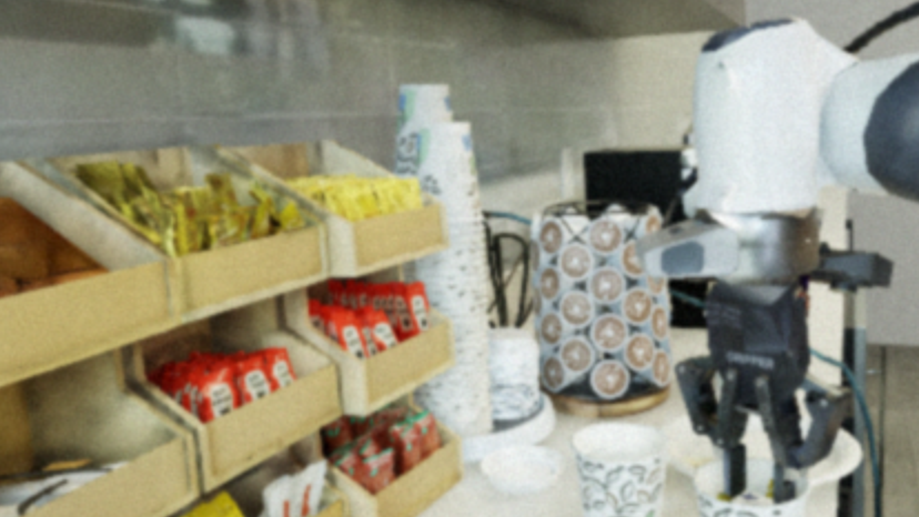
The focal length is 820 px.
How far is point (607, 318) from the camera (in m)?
1.065
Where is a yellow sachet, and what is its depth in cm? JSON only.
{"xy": [223, 509], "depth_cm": 68.4}
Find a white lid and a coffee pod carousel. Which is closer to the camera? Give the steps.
White lid: at (536, 473), depth ≈ 91.9 cm
Coffee pod carousel: at (567, 249), depth ≈ 106.9 cm
Compare the depths: 91.9 < 106.9
Answer: white lid
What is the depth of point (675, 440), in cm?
96.8
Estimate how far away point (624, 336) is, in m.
1.067
